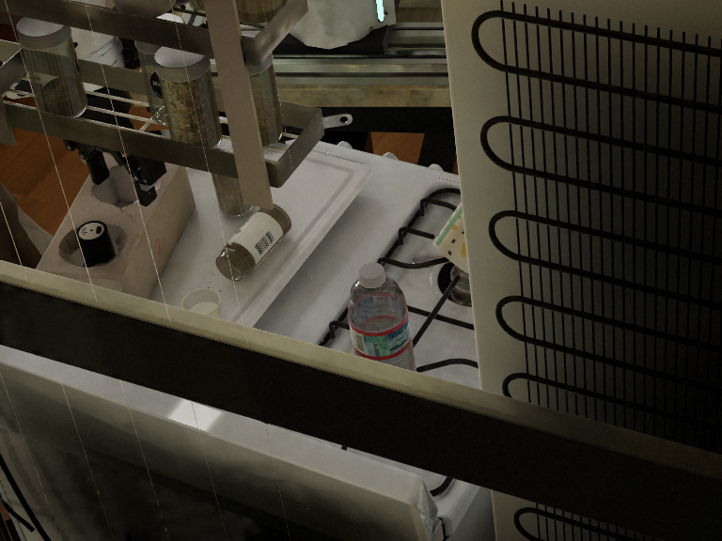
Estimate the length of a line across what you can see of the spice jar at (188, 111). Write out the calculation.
Real size ≈ 4.2 cm
Endpoints: (166, 116), (217, 107)
Size in the image = √((217 - 166)² + (116 - 107)²) = 52 px
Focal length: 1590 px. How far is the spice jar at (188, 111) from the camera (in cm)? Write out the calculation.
Distance = focal length × real size / size in the image = 1590 × 4.2 / 52 = 128.4 cm
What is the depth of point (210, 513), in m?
1.748
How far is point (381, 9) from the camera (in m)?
2.312
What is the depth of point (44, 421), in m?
1.774
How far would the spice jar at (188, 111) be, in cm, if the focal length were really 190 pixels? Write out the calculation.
Distance = focal length × real size / size in the image = 190 × 4.2 / 52 = 15.3 cm
